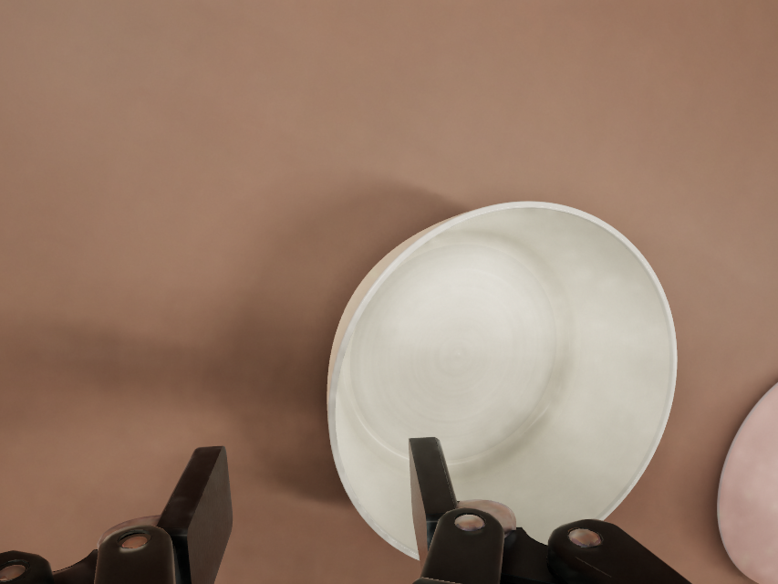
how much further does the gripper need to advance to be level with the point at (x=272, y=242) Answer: Only counting the approach direction, the point at (x=272, y=242) is forward of the fingertip plane by 0.072 m.
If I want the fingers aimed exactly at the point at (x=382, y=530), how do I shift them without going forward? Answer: The sideways and vertical offset from the gripper's axis to the point at (x=382, y=530) is 0.015 m right and 0.032 m down.
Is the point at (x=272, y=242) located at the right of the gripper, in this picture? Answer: Nope.
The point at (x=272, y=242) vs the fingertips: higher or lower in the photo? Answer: The point at (x=272, y=242) is higher in the photo.
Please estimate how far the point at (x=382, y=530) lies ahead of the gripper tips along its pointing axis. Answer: Along where the gripper points, the separation between its tips and the point at (x=382, y=530) is 0.029 m.
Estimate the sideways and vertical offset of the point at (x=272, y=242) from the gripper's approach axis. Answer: The sideways and vertical offset from the gripper's axis to the point at (x=272, y=242) is 0.020 m left and 0.050 m up.
